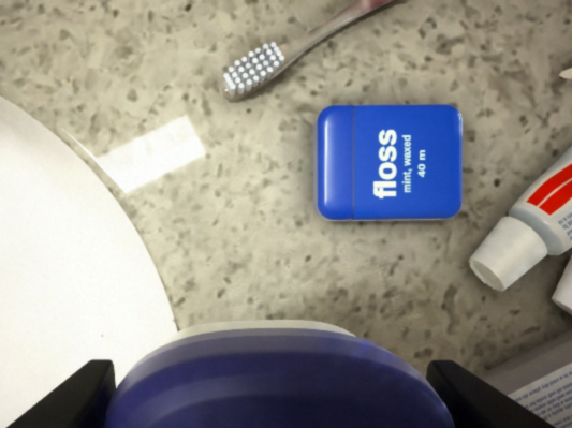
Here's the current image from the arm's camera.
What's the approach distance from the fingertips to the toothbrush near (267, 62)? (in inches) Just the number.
4.8
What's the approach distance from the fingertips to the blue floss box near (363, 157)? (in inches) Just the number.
4.3
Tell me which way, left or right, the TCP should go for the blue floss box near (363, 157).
right
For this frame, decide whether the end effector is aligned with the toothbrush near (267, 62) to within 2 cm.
no
